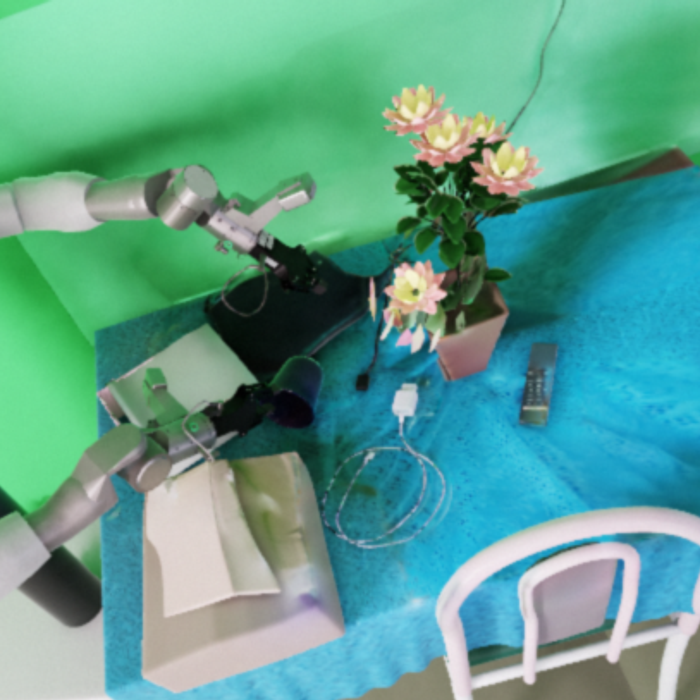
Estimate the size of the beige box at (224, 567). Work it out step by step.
True size: about 31.4 cm
Endpoints: (201, 464), (248, 670)
Apparent size = sqrt((248 - 201)^2 + (670 - 464)^2) = 211 px
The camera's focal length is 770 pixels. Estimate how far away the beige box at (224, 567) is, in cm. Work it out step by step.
Distance from the camera = focal length * true size / apparent size = 770 * 31.4 / 211 = 114.6 cm
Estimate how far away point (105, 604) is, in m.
1.229
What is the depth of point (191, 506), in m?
1.159
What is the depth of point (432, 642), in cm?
120.7
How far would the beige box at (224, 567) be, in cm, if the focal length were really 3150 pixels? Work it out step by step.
Distance from the camera = focal length * true size / apparent size = 3150 * 31.4 / 211 = 468.8 cm
